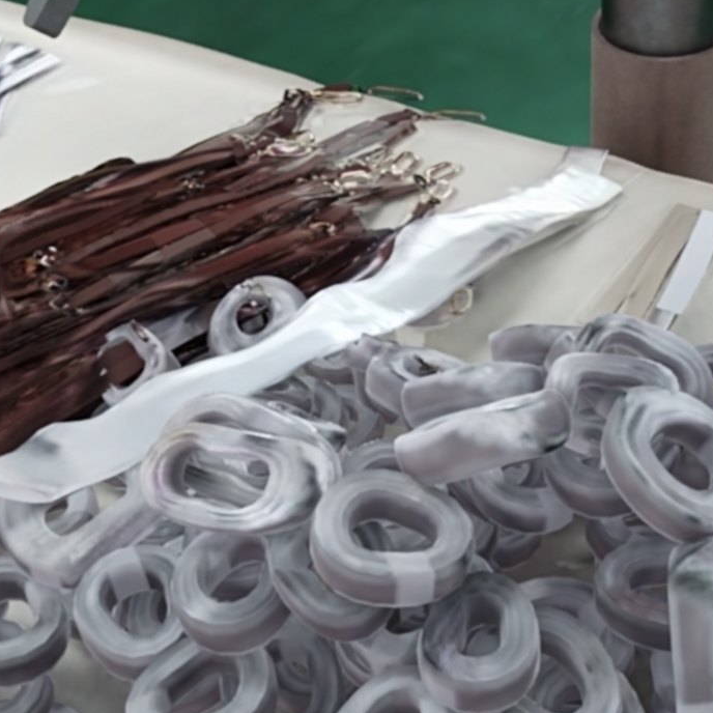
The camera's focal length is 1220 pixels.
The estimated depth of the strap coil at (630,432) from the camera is 69.2 centimeters.
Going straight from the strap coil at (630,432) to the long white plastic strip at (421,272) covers 39.7 centimeters.
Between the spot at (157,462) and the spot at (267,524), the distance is 8.9 centimeters.
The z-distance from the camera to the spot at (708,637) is 61.7 centimeters.
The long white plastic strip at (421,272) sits 105.8 centimeters from the camera.
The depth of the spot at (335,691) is 79.8 centimeters.
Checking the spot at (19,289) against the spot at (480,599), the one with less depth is the spot at (480,599).
